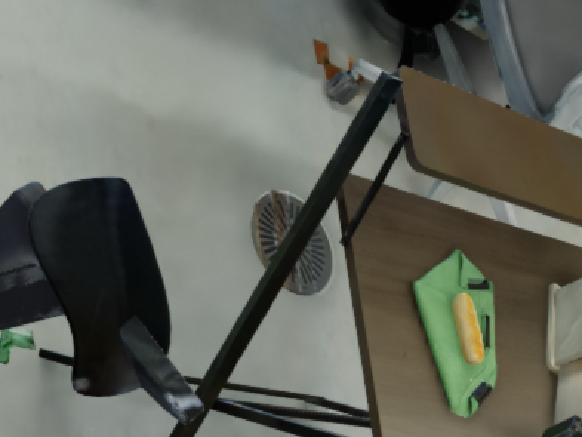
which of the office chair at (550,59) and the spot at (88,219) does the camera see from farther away office chair at (550,59)
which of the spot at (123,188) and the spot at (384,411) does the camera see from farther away spot at (384,411)
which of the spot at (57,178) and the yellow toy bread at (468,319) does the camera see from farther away spot at (57,178)
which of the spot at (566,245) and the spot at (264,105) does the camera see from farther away spot at (264,105)
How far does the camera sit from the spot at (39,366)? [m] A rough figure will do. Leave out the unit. 2.2
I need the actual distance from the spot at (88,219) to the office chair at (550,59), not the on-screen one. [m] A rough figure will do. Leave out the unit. 1.7
